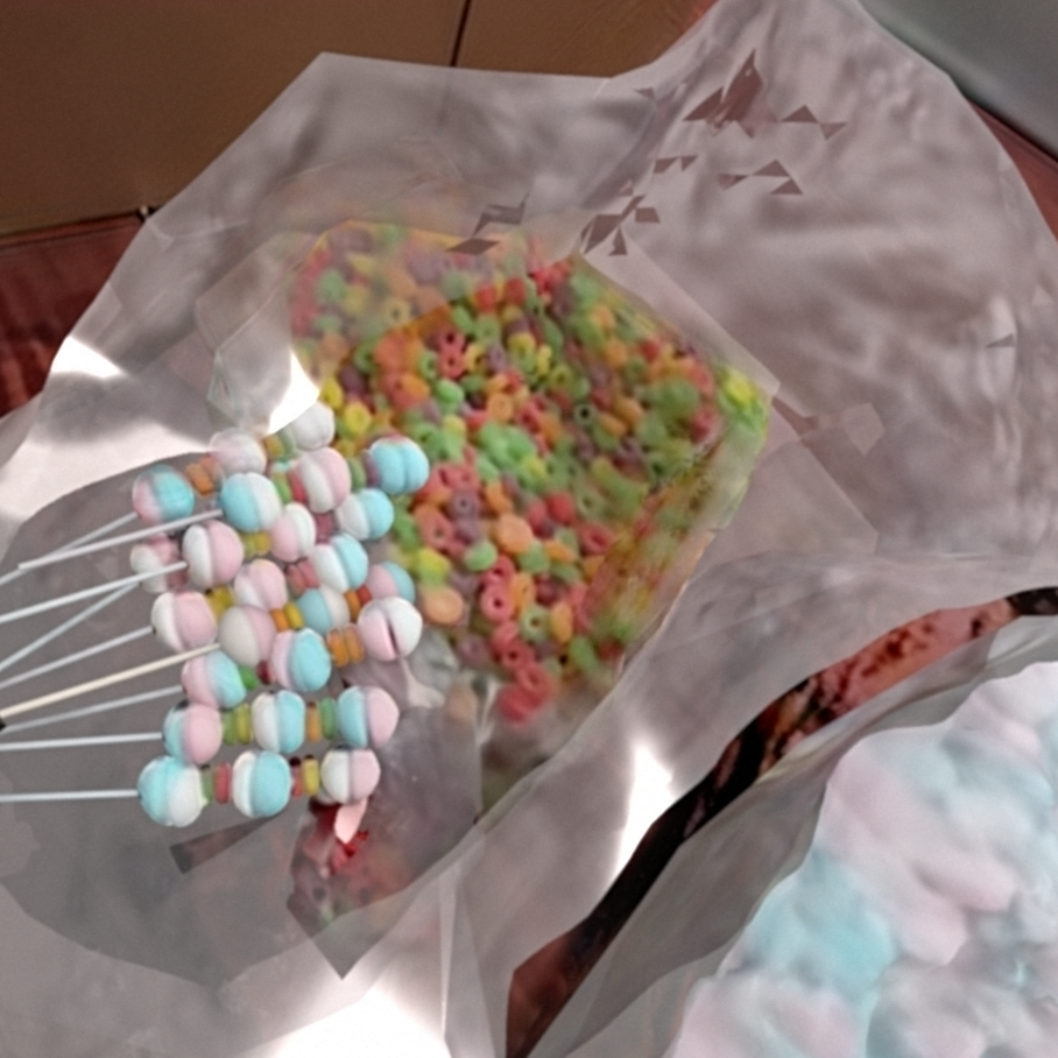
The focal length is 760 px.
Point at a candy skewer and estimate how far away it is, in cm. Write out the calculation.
Position in the image: (372, 723)
Opposite edges: (182, 699), (188, 762)
Apparent size = √((188 - 182)² + (762 - 699)²) = 63 px
Actual size ≈ 2.7 cm
Depth = focal length × actual size / apparent size = 760 × 2.7 / 63 = 32.6 cm
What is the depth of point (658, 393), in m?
0.460
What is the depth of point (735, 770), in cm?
41.2
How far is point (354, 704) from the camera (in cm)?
33.5
